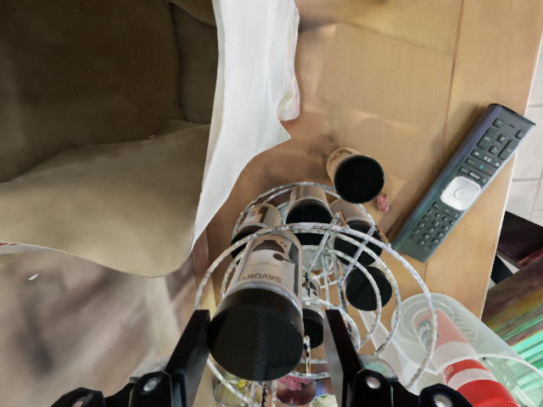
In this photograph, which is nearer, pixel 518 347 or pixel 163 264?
pixel 163 264

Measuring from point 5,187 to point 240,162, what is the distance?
0.265ft

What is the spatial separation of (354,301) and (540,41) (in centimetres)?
32.6

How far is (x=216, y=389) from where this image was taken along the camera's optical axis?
40.5 cm

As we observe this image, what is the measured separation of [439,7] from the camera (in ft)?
0.84

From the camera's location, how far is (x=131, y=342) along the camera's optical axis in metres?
0.23

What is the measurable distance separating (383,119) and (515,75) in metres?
0.14

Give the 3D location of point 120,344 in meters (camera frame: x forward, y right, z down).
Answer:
(0.212, -0.123, 0.115)

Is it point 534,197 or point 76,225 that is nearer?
point 76,225

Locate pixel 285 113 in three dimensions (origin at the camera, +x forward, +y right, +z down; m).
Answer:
(0.252, 0.014, -0.089)

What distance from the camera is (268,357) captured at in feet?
0.39

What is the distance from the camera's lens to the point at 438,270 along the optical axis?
342 mm

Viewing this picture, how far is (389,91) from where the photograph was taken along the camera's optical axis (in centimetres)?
28.5

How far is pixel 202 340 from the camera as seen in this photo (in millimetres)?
113

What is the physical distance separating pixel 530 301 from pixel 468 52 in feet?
1.58

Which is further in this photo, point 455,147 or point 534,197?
point 534,197

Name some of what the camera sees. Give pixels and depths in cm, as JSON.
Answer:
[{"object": "silver wire stand", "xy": [311, 261], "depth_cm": 20.4}, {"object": "dark remote", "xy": [478, 153], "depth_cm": 26.8}]

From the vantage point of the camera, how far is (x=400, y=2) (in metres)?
0.26
